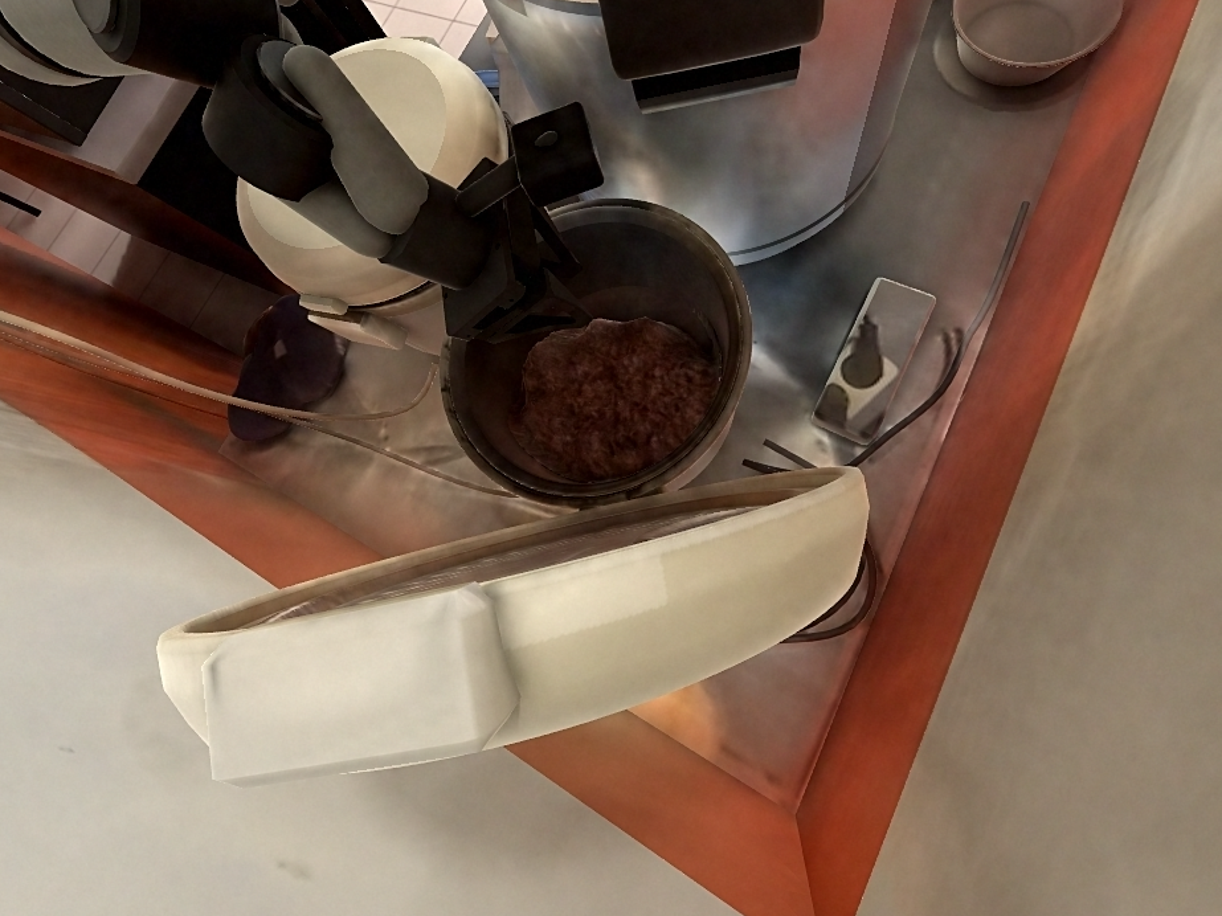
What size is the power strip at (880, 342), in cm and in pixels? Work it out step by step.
True size ≈ 17.0 cm
Edges: (839, 435), (906, 286)
Apparent size = √((906 − 839)² + (435 − 286)²) = 163 px
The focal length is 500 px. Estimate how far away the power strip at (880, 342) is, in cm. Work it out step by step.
Depth = focal length × true size / apparent size = 500 × 17.0 / 163 = 52.1 cm
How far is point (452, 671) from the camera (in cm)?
8.6
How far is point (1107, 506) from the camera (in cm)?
23.2
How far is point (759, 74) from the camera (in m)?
0.30
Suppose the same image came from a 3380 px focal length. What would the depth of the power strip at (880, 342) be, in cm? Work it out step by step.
Depth = focal length × true size / apparent size = 3380 × 17.0 / 163 = 352.5 cm
